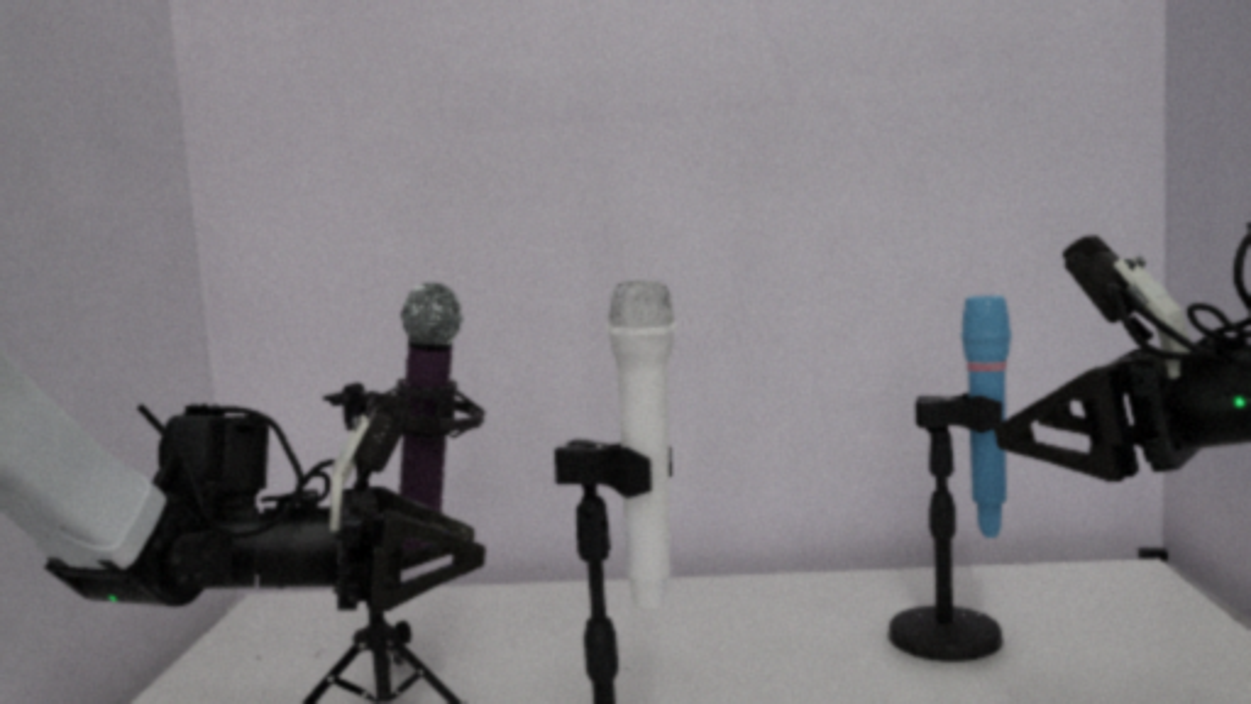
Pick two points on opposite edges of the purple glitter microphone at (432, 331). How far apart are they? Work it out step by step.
Physical size ≈ 8.8 cm
Edges: (432, 283), (432, 388)
Size in pixels = 388 − 283 = 105 px
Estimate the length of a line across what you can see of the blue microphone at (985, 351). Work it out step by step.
Physical size ≈ 9.5 cm
Edges: (985, 296), (985, 395)
Size in pixels = 395 − 296 = 99 px
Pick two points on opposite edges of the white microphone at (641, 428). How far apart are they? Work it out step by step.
Physical size ≈ 23.5 cm
Edges: (641, 281), (641, 608)
Size in pixels = 608 − 281 = 327 px
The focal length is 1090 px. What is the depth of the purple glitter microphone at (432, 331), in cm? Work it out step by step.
Distance from the camera = focal length × physical size / size in pixels = 1090 × 8.8 / 105 = 91.4 cm
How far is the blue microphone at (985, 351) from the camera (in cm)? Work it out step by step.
Distance from the camera = focal length × physical size / size in pixels = 1090 × 9.5 / 99 = 104.6 cm
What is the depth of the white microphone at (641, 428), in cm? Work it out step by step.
Distance from the camera = focal length × physical size / size in pixels = 1090 × 23.5 / 327 = 78.3 cm
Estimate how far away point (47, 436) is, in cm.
60.1
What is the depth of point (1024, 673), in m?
1.016
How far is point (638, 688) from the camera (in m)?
1.035
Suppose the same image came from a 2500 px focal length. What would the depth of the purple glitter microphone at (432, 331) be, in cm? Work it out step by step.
Distance from the camera = focal length × physical size / size in pixels = 2500 × 8.8 / 105 = 209.5 cm
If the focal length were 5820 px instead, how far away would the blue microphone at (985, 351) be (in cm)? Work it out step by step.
Distance from the camera = focal length × physical size / size in pixels = 5820 × 9.5 / 99 = 558.5 cm
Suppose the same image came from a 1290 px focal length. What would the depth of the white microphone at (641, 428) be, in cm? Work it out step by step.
Distance from the camera = focal length × physical size / size in pixels = 1290 × 23.5 / 327 = 92.7 cm
